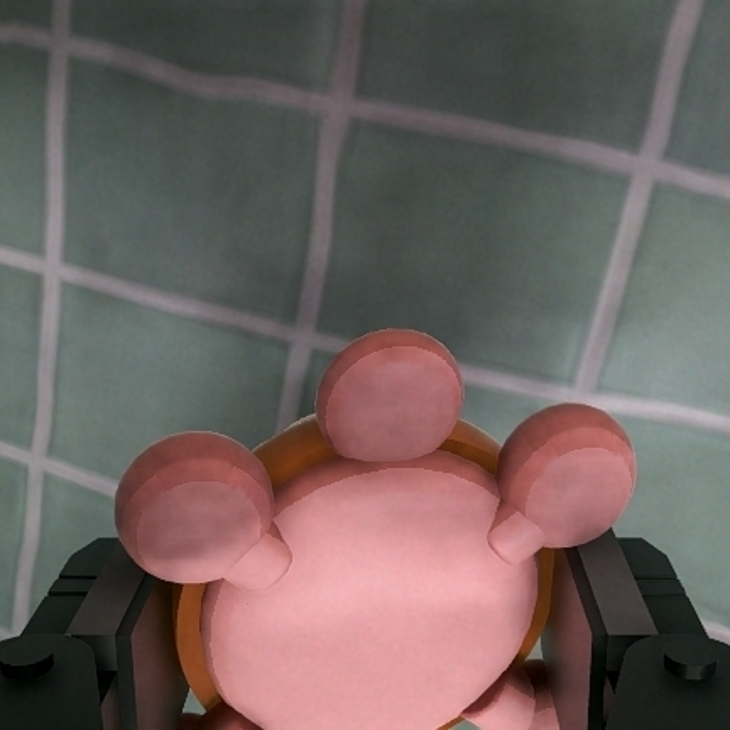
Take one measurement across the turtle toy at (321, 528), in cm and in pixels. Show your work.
Actual span ≈ 5.4 cm
Endpoints: (116, 528), (609, 528)
Span in pixels = 609 - 116 = 493 px
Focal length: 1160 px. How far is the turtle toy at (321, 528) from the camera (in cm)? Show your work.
Distance = focal length × actual span / span in pixels = 1160 × 5.4 / 493 = 12.7 cm
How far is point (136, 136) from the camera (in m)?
0.187
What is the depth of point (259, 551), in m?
0.121
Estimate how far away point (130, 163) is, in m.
0.189
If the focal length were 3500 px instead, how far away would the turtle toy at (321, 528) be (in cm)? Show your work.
Distance = focal length × actual span / span in pixels = 3500 × 5.4 / 493 = 38.3 cm
